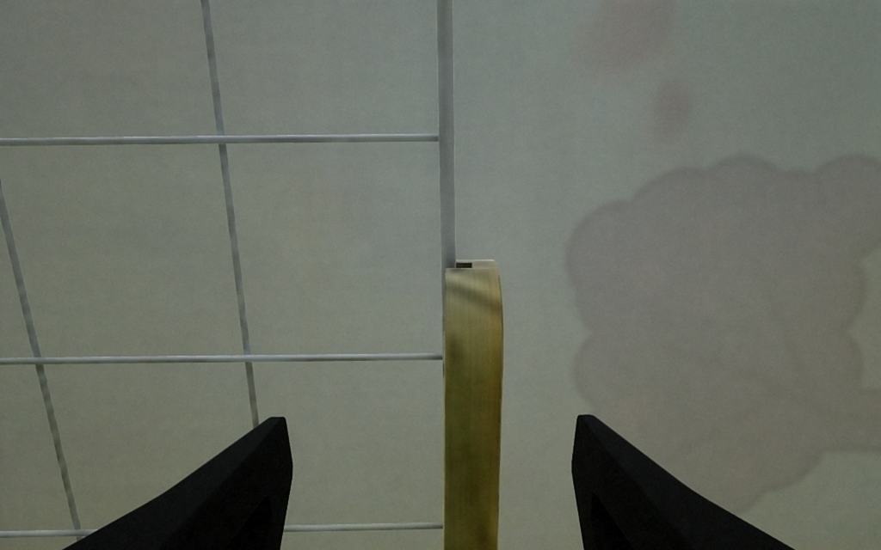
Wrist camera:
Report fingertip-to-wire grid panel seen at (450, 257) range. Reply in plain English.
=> That's about 41 mm.
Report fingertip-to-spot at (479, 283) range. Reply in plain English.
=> That's about 34 mm.
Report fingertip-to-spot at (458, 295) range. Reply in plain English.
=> That's about 30 mm.
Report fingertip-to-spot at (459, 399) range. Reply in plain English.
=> That's about 11 mm.
